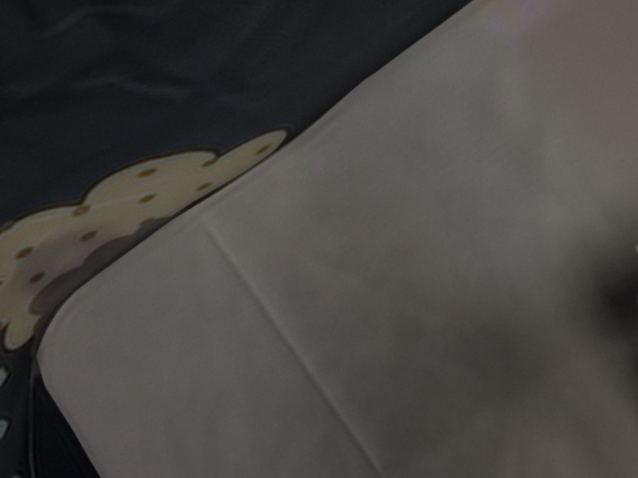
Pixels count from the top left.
A string stretched from the spot at [408, 103] to the spot at [577, 418] would measure 18 cm.
From where the picture was taken, the spot at [375, 105] is about 39 cm away.
Looking through the camera, the spot at [612, 117] is about 36 cm away.
The 3D distance between the spot at [375, 105] and the spot at [118, 289] comes to 18 cm.
From the spot at [189, 440] to the spot at [128, 457] it is 4 cm.
The spot at [189, 440] is at a depth of 42 cm.
Relative to the camera, the spot at [408, 103] sits at a depth of 39 cm.
The camera sees the spot at [128, 457] at a depth of 43 cm.
